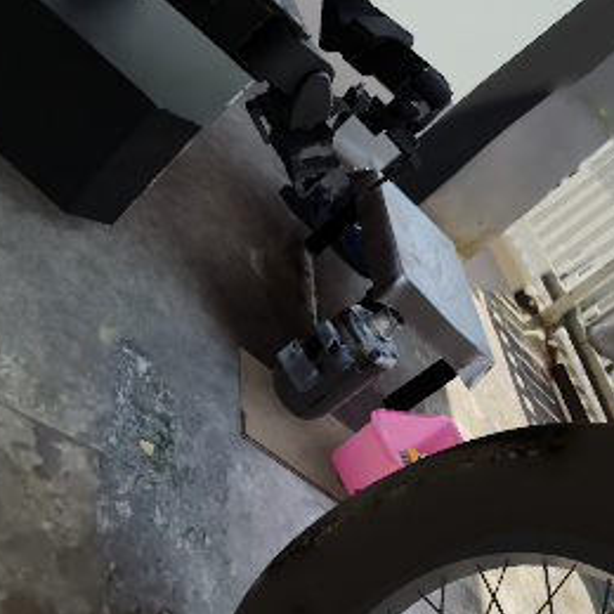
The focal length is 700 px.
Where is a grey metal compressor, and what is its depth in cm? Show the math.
Location: (336, 369)
Endpoints: (279, 400), (401, 314)
Size in pixels = sqrt((401 - 279)**2 + (400 - 314)**2) = 149 px
Actual size ~ 23.3 cm
Depth = focal length * actual size / size in pixels = 700 * 23.3 / 149 = 109.5 cm
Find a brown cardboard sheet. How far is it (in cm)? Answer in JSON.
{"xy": [305, 459], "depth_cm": 107.0}
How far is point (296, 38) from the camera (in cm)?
67.2
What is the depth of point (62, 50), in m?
0.789
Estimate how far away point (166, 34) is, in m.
1.009
